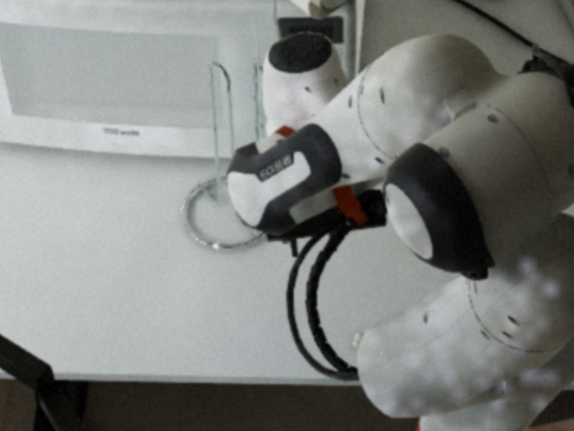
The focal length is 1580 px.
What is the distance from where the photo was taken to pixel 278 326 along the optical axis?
6.765 ft

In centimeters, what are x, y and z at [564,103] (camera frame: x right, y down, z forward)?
(22.2, -9.0, 126.4)

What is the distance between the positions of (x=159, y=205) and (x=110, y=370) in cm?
28.0

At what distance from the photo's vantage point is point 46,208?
86.56 inches

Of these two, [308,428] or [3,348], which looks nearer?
[3,348]

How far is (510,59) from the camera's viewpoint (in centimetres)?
237.0

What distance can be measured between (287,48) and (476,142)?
1.490ft

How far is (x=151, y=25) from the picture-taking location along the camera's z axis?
6.675ft

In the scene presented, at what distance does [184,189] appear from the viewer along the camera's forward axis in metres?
2.216

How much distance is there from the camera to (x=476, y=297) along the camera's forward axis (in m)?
1.364

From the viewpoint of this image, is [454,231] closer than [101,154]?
Yes

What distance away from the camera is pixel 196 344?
2047mm

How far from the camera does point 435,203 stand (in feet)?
4.029

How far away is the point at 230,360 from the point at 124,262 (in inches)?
8.57

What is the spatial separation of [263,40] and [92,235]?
367mm

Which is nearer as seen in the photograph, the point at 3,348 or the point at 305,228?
the point at 3,348

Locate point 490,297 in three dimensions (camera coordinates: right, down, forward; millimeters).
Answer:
(172, 69, 1337)
